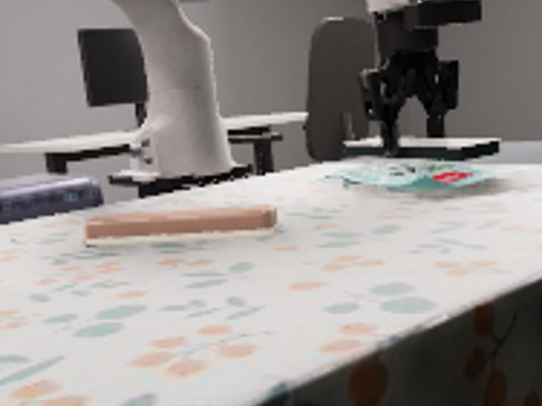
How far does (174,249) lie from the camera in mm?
699

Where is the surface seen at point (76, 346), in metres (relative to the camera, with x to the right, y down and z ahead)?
(-0.112, 0.084, 0.431)

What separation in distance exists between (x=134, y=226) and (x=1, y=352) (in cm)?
31.1

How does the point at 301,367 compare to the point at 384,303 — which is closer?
the point at 301,367

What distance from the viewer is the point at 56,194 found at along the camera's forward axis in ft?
3.92

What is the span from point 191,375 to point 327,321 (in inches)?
3.98

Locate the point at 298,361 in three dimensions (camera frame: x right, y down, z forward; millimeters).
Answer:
(14, 80, 375)

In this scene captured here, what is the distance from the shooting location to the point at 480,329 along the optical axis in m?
0.45

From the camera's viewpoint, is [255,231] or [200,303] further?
[255,231]

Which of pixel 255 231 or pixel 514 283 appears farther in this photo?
pixel 255 231

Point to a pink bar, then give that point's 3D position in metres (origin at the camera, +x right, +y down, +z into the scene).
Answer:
(148, 223), at (-0.118, 0.021, 0.733)

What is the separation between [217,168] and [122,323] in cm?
80.8

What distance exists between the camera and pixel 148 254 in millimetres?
683

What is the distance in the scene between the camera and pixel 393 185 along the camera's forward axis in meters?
0.88

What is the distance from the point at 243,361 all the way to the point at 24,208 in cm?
85.8

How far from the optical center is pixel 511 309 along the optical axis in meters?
0.47

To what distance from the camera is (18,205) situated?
1.15 m

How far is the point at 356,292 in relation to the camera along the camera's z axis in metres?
0.49
